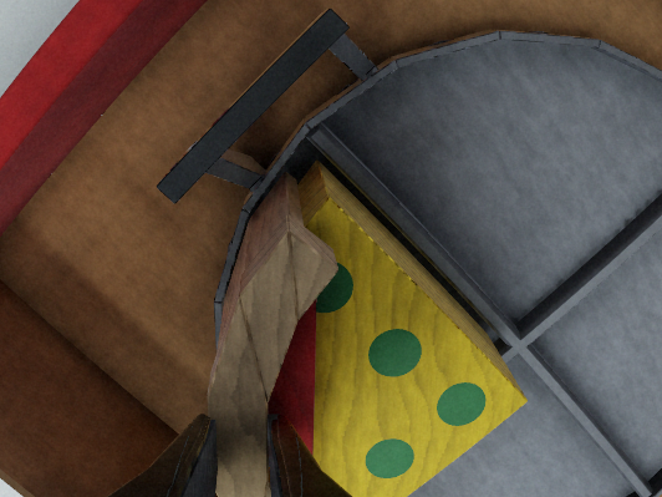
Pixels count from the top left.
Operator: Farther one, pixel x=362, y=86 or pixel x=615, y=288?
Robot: pixel x=615, y=288
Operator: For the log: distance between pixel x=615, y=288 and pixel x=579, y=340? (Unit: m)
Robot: 0.019
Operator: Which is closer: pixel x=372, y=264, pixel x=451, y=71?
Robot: pixel x=372, y=264
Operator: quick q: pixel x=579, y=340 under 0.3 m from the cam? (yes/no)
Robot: Yes
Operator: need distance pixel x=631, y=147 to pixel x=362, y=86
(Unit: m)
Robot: 0.076
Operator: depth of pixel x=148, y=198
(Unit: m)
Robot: 0.180
